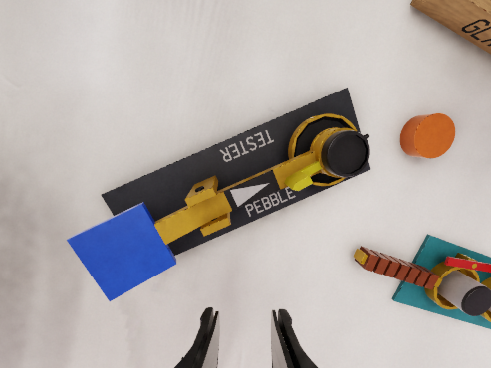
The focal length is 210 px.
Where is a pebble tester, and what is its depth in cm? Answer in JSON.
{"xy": [142, 226], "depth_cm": 12.1}
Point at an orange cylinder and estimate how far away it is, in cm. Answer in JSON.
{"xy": [417, 143], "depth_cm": 17.2}
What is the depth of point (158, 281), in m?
0.192
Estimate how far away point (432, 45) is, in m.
0.173
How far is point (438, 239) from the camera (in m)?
0.206
